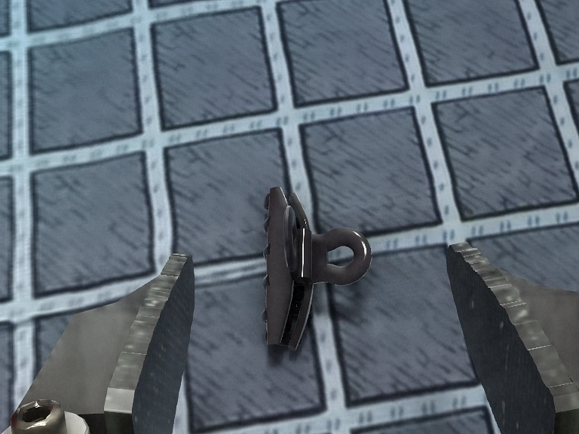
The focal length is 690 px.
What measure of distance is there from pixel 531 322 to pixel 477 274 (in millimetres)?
18

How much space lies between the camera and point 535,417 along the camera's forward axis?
3.40 inches

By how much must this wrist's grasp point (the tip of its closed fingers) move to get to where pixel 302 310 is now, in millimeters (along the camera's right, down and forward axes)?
(-3, 12, 27)

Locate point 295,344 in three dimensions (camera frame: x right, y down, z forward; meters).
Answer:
(0.002, 0.031, 0.167)

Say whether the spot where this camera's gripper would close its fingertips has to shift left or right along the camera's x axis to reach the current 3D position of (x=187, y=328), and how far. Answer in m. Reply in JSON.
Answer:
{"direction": "left", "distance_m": 0.024}

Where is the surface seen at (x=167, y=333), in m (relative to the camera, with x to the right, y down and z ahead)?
(-0.018, 0.018, 0.104)

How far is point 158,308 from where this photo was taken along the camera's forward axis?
10.1 centimetres

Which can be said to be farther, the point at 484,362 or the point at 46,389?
the point at 484,362

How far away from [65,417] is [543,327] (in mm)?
63

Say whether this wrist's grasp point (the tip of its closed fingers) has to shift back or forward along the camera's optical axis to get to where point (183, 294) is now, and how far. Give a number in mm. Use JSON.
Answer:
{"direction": "back", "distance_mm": 20}

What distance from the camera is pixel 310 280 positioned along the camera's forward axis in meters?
0.166

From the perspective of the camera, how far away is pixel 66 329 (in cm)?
9.9

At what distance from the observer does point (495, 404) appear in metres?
0.103

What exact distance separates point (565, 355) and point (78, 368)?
0.063 meters

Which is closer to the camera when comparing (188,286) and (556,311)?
(556,311)

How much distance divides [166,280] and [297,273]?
0.056m

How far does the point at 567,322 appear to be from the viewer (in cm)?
9.5

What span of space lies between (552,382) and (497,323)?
0.73 inches

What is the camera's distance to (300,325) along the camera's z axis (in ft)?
0.548

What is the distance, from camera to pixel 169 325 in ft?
0.345

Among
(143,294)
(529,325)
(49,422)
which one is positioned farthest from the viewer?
(143,294)

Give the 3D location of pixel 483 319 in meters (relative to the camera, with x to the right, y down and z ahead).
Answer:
(0.031, 0.016, 0.108)

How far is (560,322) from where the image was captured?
0.095 meters

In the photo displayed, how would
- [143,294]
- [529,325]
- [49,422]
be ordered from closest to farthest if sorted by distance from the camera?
1. [49,422]
2. [529,325]
3. [143,294]

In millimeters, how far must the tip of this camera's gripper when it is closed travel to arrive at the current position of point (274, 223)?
35

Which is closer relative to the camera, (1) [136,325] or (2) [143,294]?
(1) [136,325]

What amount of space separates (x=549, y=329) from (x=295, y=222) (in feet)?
0.251
